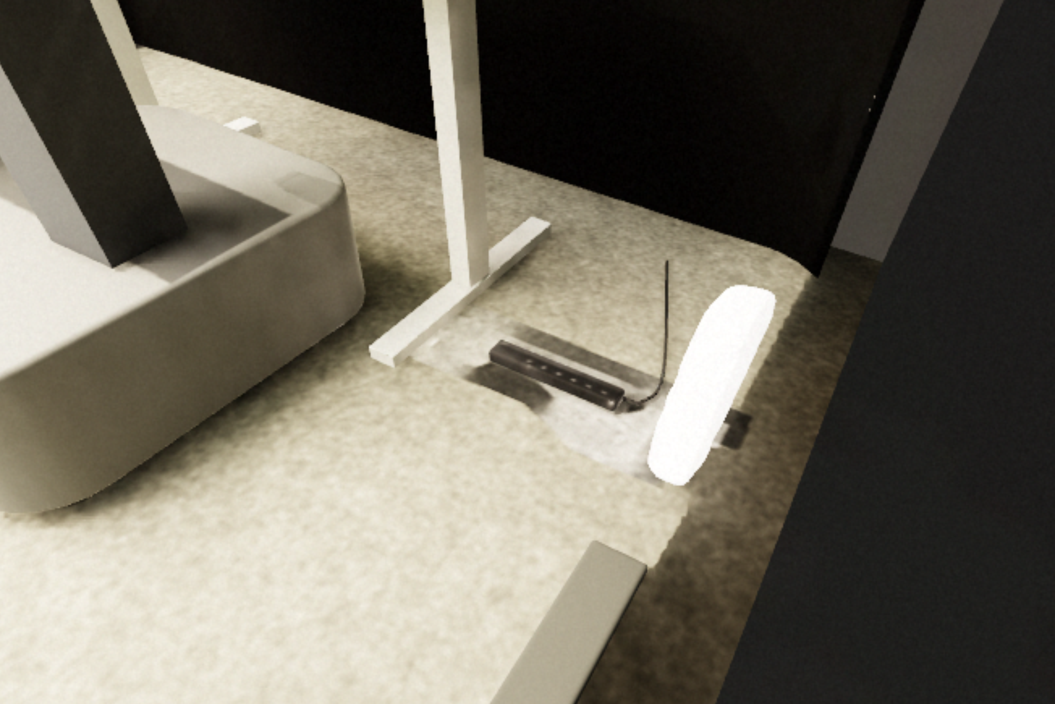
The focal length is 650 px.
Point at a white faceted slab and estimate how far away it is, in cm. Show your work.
Position in the image: (691, 421)
Endpoints: (661, 478), (751, 286)
Apparent size = √((751 − 661)² + (478 − 286)²) = 212 px
True size ≈ 33.6 cm
Distance from the camera = focal length × true size ÷ apparent size = 650 × 33.6 ÷ 212 = 103.0 cm
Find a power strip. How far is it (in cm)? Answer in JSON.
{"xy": [612, 395], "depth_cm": 128.4}
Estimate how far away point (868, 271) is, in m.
1.722
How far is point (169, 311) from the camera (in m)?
1.008
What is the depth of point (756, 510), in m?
1.161
